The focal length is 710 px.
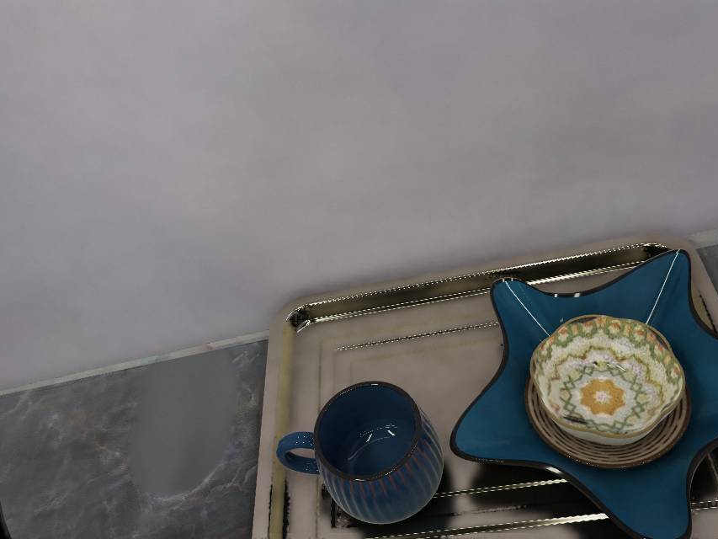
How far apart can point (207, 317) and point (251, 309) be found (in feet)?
0.13

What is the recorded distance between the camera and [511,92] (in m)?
0.49

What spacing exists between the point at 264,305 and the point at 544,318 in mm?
243

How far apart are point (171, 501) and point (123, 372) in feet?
0.48

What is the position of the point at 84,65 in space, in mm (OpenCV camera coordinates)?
(-177, -132, 455)

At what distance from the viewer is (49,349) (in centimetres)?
65.5

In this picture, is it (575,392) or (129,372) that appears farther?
(129,372)

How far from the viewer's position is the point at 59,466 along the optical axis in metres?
0.59

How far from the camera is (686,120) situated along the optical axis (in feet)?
1.72

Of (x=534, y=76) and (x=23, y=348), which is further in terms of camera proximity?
(x=23, y=348)

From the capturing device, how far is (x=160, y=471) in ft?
1.83

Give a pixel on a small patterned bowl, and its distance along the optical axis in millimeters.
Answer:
(618, 371), 491 millimeters

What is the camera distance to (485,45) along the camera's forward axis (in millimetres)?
468

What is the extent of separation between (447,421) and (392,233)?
157mm

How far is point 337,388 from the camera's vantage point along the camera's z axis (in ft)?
1.86

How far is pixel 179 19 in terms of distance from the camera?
43.9 cm

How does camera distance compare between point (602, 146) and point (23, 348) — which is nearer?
point (602, 146)

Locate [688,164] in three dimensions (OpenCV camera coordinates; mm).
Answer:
(252, -80, 554)

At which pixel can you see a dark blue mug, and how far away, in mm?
[359, 460], 513 mm
